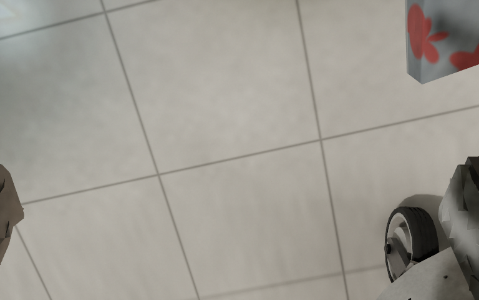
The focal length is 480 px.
Let me know the depth of the point at 448,70. Report lengths in cm. A rough figure will do. Write numbers in words.
forty centimetres
How far is it, along the gripper's heading, from the fingertips to the point at 466,10? Report lengths in cm. A rough figure will do. Write numbers in words.
twenty-eight centimetres
Work out how far the gripper fingertips are from the point at 458,32. Report lengths in cm. A rough figure will do. Write numbers in words.
thirty-five centimetres
